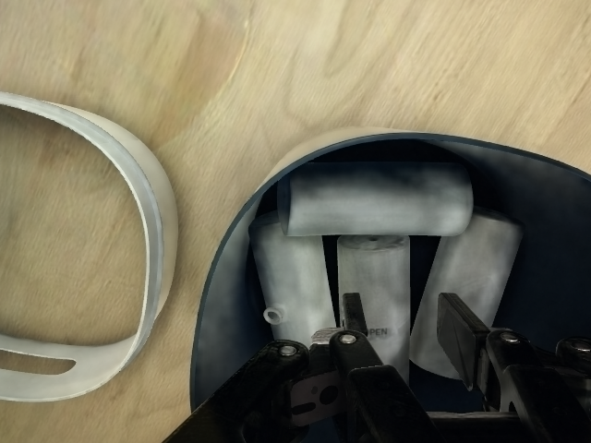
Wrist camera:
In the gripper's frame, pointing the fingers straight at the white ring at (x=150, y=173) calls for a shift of 107 mm to the left and 57 mm up.
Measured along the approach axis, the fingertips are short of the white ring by 18 mm.
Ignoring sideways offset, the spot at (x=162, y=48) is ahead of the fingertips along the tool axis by 36 mm.
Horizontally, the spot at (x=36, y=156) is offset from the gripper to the left.
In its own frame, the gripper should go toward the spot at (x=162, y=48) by 104 mm to the left and 111 mm up.
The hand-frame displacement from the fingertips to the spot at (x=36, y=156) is 168 mm to the left, 63 mm up and 36 mm forward.
